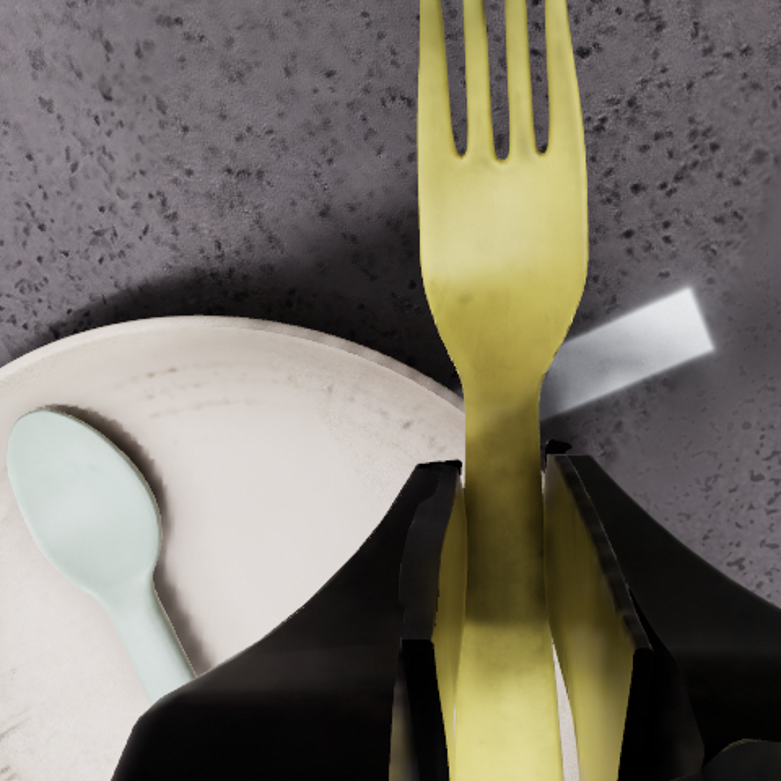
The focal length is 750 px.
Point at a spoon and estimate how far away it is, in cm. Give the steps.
Position in the image: (91, 527)
Endpoints: (26, 414), (186, 656)
Apparent size = √((186 − 26)² + (656 − 414)²) = 290 px
True size ≈ 7.6 cm
Depth = focal length × true size / apparent size = 750 × 7.6 / 290 = 19.7 cm
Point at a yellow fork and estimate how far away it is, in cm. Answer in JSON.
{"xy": [508, 729], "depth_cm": 12.9}
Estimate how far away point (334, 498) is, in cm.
20.2
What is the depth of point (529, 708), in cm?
12.7
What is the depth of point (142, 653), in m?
0.199
